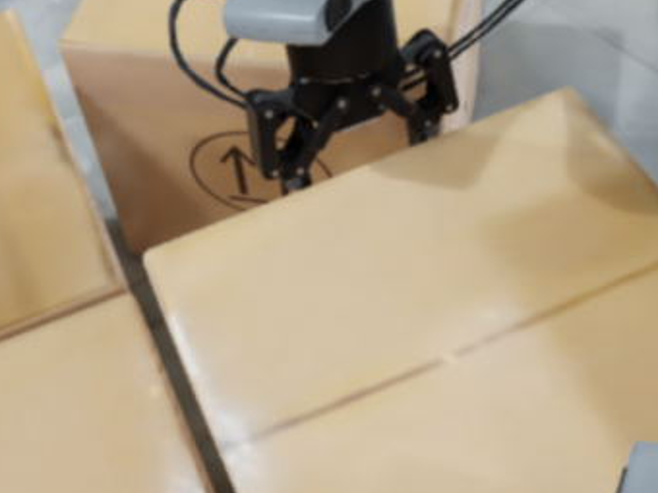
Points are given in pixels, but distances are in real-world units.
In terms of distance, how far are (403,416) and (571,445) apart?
9.7 centimetres

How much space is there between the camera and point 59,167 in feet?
2.468

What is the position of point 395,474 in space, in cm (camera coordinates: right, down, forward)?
(3.8, 12.9, 56.2)

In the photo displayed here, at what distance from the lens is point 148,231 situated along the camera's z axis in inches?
41.17

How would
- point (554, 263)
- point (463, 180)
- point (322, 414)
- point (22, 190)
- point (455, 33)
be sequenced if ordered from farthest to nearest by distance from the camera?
point (455, 33), point (22, 190), point (463, 180), point (554, 263), point (322, 414)

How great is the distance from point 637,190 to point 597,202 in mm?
29

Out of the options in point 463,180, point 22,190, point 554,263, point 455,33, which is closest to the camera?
point 554,263

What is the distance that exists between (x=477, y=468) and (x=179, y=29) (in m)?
0.464

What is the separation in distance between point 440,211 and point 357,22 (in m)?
0.144

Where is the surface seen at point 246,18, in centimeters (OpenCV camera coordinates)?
(-4.7, -13.0, 56.2)

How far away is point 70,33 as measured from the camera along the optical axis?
0.842m

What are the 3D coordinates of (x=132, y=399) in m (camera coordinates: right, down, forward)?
(-0.126, 0.098, 0.637)

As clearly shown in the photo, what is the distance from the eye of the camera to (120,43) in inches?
32.71

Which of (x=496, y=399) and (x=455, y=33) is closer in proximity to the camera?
(x=496, y=399)

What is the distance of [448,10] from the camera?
2.714ft

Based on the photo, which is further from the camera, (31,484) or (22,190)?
(22,190)

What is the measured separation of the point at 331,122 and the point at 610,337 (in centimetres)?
22.8

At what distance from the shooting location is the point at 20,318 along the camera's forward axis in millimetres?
675

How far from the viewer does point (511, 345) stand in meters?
0.607

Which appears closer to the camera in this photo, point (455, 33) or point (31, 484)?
point (31, 484)

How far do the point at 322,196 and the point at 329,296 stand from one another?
0.084 m

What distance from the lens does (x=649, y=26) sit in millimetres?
1253

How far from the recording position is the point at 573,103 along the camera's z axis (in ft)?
2.357
